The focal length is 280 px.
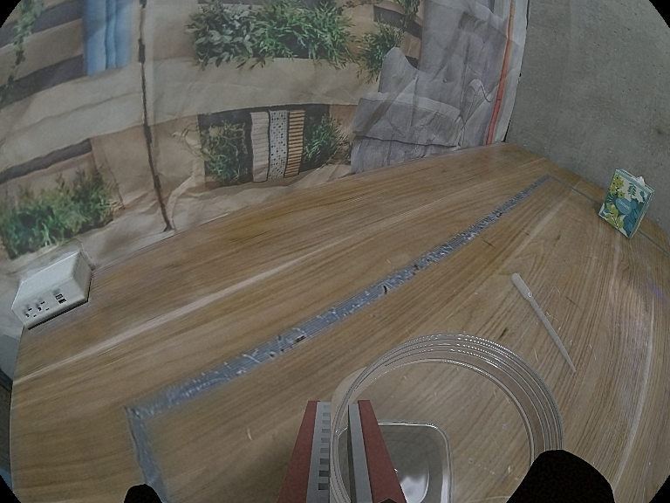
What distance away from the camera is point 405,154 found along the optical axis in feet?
2.035

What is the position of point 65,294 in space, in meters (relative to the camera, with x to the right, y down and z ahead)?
(-0.367, 0.059, 0.248)

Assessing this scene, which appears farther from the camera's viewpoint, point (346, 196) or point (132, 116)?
point (346, 196)

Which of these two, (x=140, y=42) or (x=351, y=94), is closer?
(x=140, y=42)

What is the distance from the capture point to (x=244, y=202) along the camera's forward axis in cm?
45.7

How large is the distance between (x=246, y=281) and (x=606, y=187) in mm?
1131

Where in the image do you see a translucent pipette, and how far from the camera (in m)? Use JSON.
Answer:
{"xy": [522, 285], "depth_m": 0.294}

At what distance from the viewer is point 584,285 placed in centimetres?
30.0

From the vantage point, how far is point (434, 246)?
14.68 inches

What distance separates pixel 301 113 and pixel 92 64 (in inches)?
12.61

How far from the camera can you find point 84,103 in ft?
0.669

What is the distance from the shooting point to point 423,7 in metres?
0.413

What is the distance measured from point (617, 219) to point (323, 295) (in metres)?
0.716

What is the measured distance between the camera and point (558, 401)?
0.182 m

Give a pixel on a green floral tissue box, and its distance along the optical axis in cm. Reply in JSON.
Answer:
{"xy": [615, 206], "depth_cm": 41.7}

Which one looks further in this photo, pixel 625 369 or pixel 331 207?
pixel 331 207

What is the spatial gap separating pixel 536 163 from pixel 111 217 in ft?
3.630

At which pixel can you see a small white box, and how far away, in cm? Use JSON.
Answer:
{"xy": [50, 301], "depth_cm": 23.3}

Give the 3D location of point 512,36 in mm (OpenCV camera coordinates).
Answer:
(593, -719, 592)

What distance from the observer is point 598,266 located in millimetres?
331
